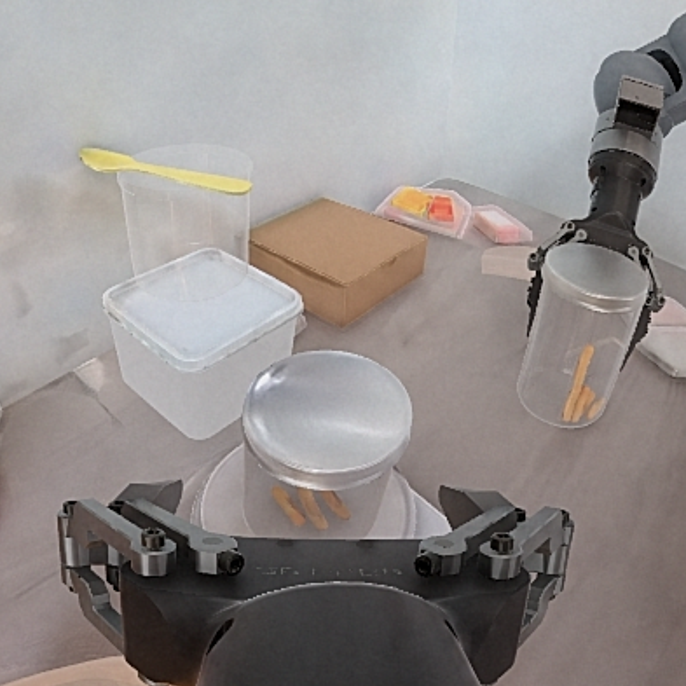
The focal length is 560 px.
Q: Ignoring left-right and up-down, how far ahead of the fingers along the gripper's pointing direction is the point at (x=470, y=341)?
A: 33.7 cm
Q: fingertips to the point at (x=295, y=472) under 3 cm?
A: no
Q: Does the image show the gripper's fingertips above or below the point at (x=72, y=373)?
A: below
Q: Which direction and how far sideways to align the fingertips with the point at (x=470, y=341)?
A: right: 17.8 cm
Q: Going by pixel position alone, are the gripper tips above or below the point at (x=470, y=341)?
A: below
